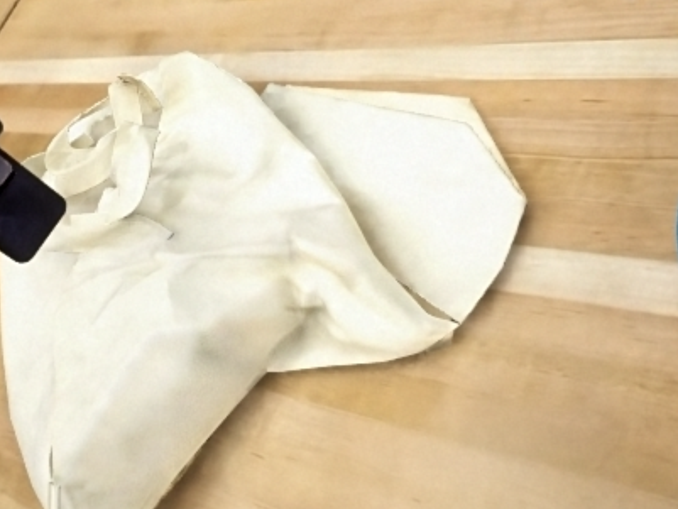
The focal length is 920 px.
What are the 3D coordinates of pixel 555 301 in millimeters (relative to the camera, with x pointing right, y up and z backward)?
(103, -22, -456)

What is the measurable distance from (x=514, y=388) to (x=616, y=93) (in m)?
0.169

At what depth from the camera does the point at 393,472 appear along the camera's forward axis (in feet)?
1.488

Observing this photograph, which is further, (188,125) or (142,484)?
(188,125)

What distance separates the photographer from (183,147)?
575 mm

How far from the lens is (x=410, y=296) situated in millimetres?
470

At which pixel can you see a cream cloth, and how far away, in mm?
(176, 281), 481 mm

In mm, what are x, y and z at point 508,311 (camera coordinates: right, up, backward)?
(83, -28, -465)

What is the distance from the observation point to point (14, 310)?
621mm

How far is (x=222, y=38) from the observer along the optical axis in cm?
69.1

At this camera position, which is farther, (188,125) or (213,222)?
(188,125)

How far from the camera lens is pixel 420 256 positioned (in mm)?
491

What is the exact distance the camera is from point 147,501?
0.475 metres

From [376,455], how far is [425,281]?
0.090 meters

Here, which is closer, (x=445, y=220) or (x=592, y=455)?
(x=592, y=455)

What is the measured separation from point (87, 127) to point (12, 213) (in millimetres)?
438

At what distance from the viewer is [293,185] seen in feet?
1.750

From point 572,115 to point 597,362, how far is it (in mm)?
142
